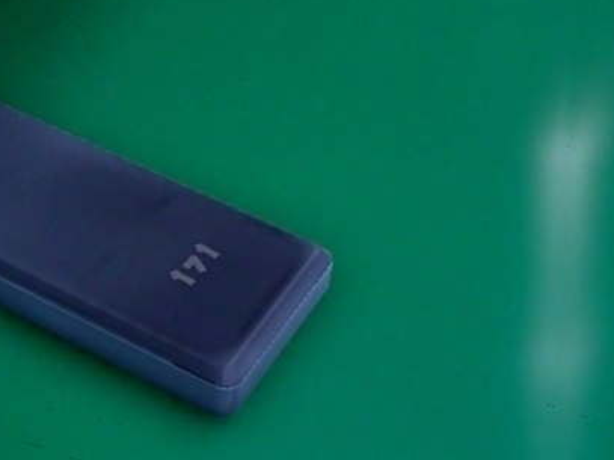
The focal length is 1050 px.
- the point at (x=334, y=367) → the navy blue rectangular slab at (x=153, y=317) length: 40 mm
- depth at the navy blue rectangular slab at (x=153, y=317): 204 mm
- closest between the point at (x=225, y=151) and the point at (x=183, y=219): the point at (x=183, y=219)
- range to the point at (x=322, y=377): 214 mm
- distance between the point at (x=322, y=377) and the point at (x=183, y=219): 46 mm
- range to the point at (x=294, y=323): 218 mm
- dist the point at (x=39, y=116) to the point at (x=225, y=151): 48 mm
- depth of the point at (x=27, y=186): 227 mm
